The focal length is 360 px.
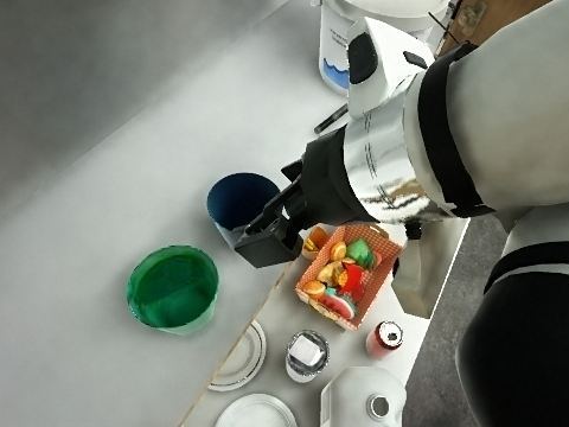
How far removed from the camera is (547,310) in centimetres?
12.2

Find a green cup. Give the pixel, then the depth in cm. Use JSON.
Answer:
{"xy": [167, 281], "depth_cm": 39.7}

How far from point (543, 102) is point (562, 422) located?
4.32 inches

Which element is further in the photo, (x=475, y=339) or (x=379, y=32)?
(x=379, y=32)

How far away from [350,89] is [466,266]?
2045mm

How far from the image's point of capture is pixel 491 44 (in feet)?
0.484

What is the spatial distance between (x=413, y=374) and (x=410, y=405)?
0.133 metres

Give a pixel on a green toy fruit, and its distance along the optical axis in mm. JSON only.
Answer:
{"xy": [356, 254], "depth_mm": 947}

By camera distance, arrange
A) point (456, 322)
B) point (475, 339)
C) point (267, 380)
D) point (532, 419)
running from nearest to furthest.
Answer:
point (532, 419)
point (475, 339)
point (267, 380)
point (456, 322)

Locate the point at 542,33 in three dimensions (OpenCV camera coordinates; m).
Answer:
(0.097, -0.068, 0.127)

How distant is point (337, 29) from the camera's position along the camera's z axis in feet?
1.710

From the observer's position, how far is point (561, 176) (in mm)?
133

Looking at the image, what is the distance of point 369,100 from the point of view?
202 millimetres

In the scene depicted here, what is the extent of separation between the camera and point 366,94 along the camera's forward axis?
206mm

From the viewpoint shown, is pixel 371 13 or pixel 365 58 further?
pixel 371 13

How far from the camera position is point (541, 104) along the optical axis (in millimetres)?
125

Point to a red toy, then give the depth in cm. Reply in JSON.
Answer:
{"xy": [350, 284], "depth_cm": 90.5}

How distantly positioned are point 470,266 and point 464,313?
0.292 m

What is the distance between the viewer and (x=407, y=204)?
19.4cm

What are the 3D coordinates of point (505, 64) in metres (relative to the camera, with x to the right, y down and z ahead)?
(0.088, -0.059, 0.136)

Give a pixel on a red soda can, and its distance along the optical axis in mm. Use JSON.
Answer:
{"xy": [383, 332], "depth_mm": 791}
